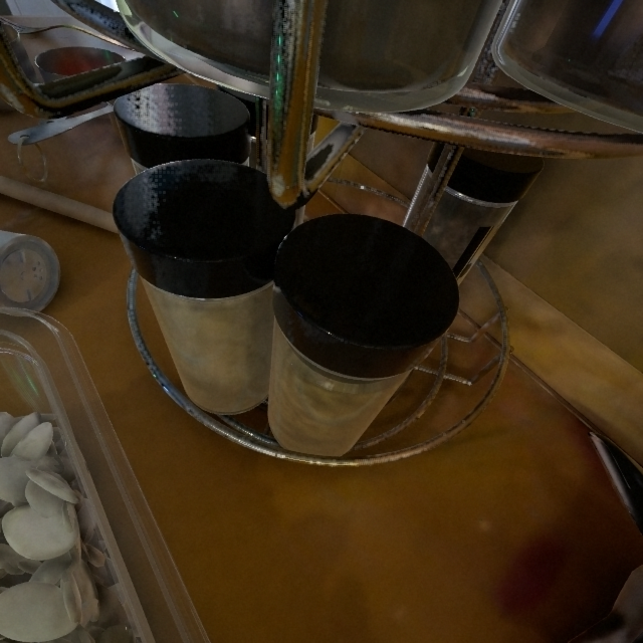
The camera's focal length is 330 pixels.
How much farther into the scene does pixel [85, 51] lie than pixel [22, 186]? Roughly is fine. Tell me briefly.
by 9cm
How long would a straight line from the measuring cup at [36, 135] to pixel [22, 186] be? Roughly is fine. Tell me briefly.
Best guess: 3cm.
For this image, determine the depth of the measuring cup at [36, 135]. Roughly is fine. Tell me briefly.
Somewhere near 21cm.
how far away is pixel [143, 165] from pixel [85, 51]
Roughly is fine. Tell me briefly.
It's about 33cm.
